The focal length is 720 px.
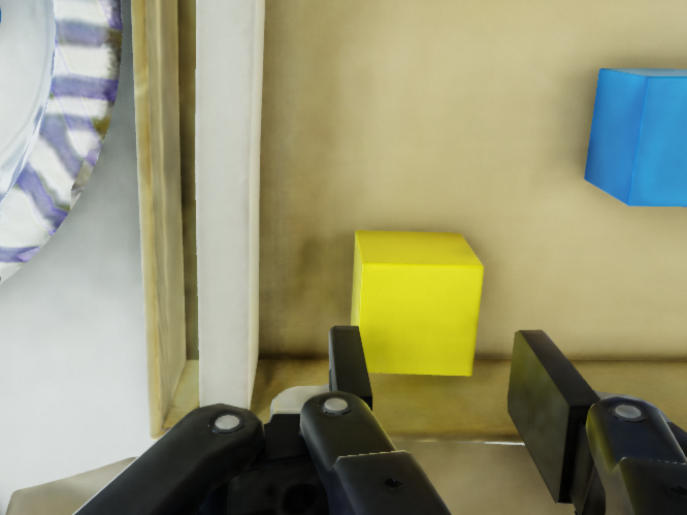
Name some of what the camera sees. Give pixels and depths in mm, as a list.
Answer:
- yellow cube (430, 313): 178 mm

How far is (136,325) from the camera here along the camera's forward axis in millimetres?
210

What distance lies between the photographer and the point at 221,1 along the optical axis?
14.6cm

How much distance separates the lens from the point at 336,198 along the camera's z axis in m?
0.198

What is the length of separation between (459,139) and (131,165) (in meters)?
0.089

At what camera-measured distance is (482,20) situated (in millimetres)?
185

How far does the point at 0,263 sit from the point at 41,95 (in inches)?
1.81

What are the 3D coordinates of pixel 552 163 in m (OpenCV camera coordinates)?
(0.055, -0.025, 0.197)

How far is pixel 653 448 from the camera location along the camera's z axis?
115 mm

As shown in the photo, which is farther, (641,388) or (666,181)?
(641,388)

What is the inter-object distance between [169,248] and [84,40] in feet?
0.180

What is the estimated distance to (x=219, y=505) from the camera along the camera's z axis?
11.5 centimetres

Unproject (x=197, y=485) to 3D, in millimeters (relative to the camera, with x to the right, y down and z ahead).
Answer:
(-21, 33, 102)

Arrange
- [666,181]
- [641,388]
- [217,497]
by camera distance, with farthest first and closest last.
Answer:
[641,388]
[666,181]
[217,497]

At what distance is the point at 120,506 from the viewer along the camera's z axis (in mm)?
94

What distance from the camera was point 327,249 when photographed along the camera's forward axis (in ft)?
0.664

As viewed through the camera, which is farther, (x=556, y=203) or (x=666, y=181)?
(x=556, y=203)
